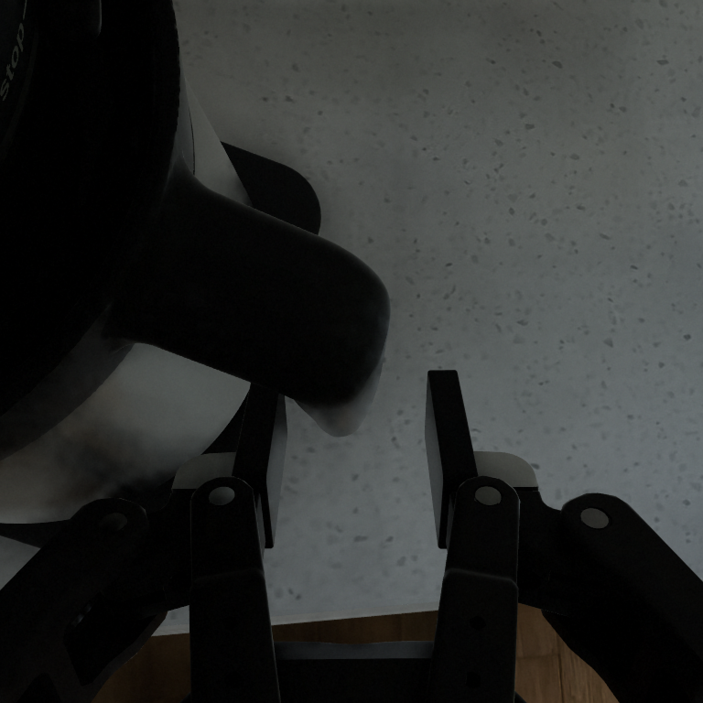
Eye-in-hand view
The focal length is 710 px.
The separation between the fingertips and the point at [689, 419] measures 231 mm.
The lateral correction needed for the point at [396, 461] is to the right.
Along where the gripper points, the separation between its tips and the point at [396, 461] is 99 mm.
